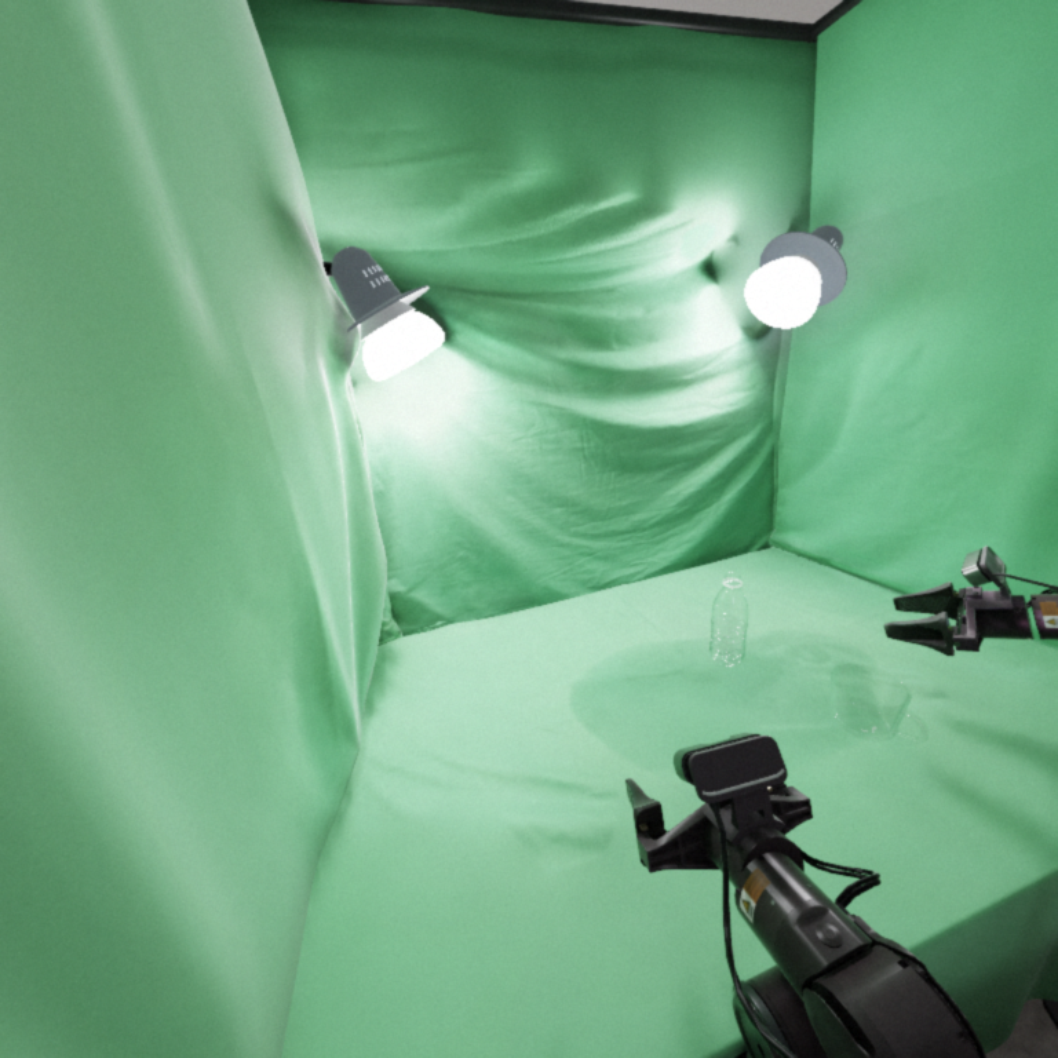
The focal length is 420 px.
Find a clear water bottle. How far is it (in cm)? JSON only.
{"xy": [732, 606], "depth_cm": 72.1}
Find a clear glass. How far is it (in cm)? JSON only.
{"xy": [864, 695], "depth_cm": 64.3}
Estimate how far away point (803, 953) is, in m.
0.257
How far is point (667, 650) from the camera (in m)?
0.828
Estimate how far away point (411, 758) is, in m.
0.651
